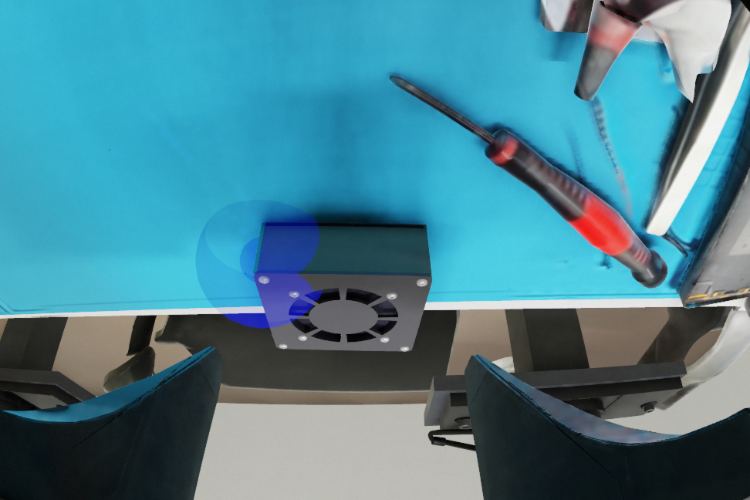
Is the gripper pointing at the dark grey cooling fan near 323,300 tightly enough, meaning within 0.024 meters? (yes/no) yes
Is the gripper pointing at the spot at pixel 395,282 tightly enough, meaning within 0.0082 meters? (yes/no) no
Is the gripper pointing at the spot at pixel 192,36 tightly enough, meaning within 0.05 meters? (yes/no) no
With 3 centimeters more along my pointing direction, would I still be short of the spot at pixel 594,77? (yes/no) no
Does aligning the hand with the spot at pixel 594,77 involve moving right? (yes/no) yes
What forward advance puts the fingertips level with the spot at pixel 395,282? roughly 2.4 centimeters
